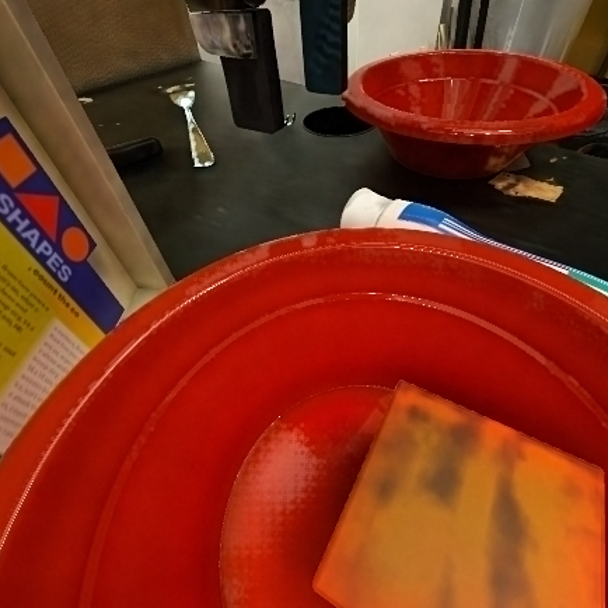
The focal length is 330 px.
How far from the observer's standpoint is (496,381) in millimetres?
108

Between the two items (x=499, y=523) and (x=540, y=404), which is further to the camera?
(x=540, y=404)

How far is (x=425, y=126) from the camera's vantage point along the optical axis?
179mm

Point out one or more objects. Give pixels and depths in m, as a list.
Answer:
- red bowl (468, 125): 0.173 m
- silver utensil (199, 152): 0.278 m

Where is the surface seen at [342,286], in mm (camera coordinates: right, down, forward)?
(15, -7, 120)

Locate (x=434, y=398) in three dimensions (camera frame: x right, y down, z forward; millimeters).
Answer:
(33, 23, 80)

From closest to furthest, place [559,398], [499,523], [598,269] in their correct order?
[499,523]
[559,398]
[598,269]

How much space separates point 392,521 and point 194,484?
66mm

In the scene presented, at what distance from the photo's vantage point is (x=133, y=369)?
95 mm

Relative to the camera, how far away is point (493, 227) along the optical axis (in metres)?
0.193

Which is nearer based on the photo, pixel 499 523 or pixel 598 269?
pixel 499 523

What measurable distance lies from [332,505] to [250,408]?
0.042 m

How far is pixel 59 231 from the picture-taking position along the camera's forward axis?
0.125 meters

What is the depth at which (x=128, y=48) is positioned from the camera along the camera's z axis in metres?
0.426

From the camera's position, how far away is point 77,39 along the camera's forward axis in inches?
15.41

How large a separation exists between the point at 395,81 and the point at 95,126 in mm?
303

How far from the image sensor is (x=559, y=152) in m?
0.246

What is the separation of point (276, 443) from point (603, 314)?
111 millimetres
